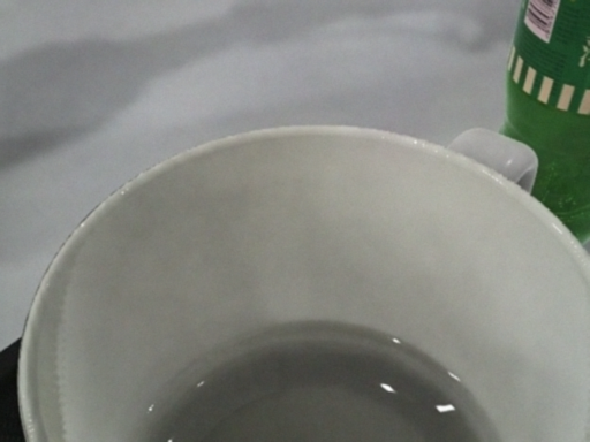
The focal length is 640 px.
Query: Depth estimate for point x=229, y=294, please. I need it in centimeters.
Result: 14.8
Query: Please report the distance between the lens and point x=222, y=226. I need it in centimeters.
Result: 13.0
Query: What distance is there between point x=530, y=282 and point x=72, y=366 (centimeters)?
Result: 7.8
